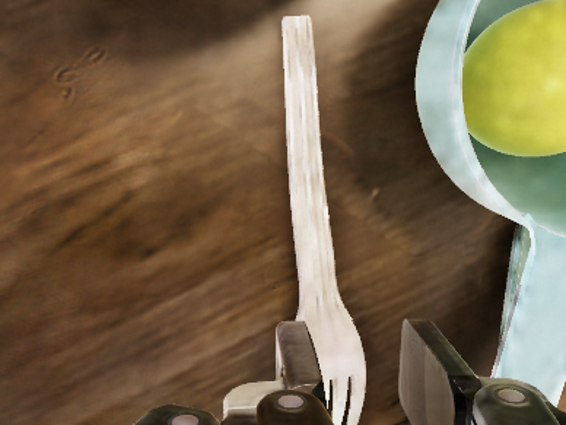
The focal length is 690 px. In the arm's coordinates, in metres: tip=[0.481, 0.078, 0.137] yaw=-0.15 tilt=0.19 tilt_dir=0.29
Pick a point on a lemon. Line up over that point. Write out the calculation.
Lemon: at (534, 95)
Going straight down, the gripper lands at: (275, 284)
Offset right in the picture ≈ 0.063 m
Offset up in the picture ≈ 0.062 m
Picture right, in the arm's axes = (cos(yaw), sin(yaw)) = (cos(-0.15), sin(-0.15)) = (0.989, -0.149)
Picture up, in the arm's axes = (-sin(yaw), cos(yaw)) = (0.149, 0.989)
Move = offset right × picture right + offset up × picture up = 0.063 × (0.989, -0.149) + 0.062 × (0.149, 0.989) = (0.072, 0.052) m
Goal = tip + move = (0.481, 0.078) + (0.072, 0.052) = (0.553, 0.130) m
Distance to move = √(0.072² + 0.052²) = 0.089 m
Lined up before the move (within 0.02 m)? 0.089 ≥ 0.02, so no
